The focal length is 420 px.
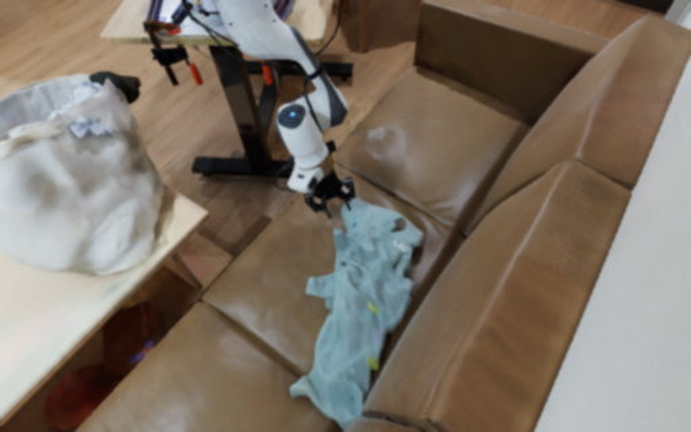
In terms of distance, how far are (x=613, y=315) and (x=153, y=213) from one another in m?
1.159

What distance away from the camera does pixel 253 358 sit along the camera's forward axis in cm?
105.0

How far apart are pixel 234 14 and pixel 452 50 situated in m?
0.919

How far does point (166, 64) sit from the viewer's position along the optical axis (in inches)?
51.72

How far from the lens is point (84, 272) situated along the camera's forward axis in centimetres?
117.1

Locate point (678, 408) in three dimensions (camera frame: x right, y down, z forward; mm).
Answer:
(235, 136, 298)

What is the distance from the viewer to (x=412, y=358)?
787mm

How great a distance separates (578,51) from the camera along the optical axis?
1.269m

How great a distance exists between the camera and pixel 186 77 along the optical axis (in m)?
2.360

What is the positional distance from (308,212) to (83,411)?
909 mm

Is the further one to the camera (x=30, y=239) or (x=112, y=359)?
(x=112, y=359)

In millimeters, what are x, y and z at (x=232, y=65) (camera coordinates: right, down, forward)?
(-372, -497, 1393)

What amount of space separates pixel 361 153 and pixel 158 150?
3.886ft

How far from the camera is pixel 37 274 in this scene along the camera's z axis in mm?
1209

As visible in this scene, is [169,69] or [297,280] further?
[169,69]

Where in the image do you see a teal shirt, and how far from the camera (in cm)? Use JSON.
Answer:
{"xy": [350, 326], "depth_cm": 102.2}

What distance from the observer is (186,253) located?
5.223 feet

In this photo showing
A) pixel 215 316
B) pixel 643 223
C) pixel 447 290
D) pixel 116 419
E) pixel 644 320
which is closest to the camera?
pixel 644 320

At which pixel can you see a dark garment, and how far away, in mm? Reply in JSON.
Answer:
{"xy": [134, 83], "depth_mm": 1196}
